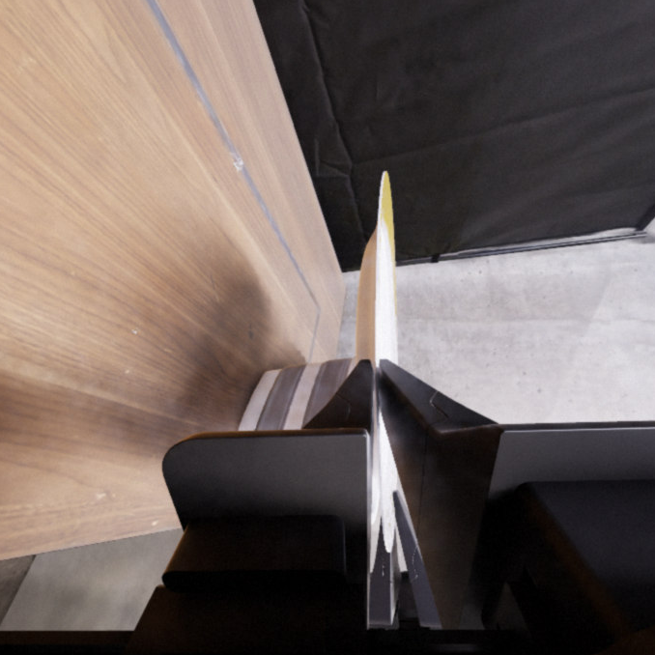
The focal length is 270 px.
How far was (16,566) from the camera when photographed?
2.773ft

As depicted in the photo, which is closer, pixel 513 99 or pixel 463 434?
pixel 463 434

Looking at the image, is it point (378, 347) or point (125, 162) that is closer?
point (378, 347)

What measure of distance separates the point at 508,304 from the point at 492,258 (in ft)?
0.67

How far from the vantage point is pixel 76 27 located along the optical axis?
8.83 inches

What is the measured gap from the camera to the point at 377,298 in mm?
103

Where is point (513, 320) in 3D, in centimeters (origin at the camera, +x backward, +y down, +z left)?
(-85.2, -2.3, -59.4)

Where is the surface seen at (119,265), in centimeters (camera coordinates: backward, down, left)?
(-25.5, -5.6, 18.7)

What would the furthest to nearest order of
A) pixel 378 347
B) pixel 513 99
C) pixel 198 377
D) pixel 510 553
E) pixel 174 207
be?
1. pixel 513 99
2. pixel 198 377
3. pixel 174 207
4. pixel 378 347
5. pixel 510 553

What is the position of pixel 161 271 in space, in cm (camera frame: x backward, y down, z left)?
(-29.7, -5.9, 17.3)

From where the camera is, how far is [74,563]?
0.83 meters

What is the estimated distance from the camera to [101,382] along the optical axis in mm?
242

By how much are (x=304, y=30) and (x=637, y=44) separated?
55.7 centimetres

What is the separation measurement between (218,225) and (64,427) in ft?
0.91

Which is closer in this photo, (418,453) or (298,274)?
(418,453)

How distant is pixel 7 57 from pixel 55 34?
48 mm

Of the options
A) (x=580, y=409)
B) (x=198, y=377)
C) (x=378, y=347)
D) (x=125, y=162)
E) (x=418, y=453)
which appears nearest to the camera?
(x=418, y=453)

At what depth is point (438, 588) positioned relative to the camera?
60 mm

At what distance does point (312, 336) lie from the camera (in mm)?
728

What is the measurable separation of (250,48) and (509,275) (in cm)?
93.7

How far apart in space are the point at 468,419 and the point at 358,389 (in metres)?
0.03

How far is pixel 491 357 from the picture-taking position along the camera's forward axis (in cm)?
81.3

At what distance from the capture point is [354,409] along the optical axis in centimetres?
6.7
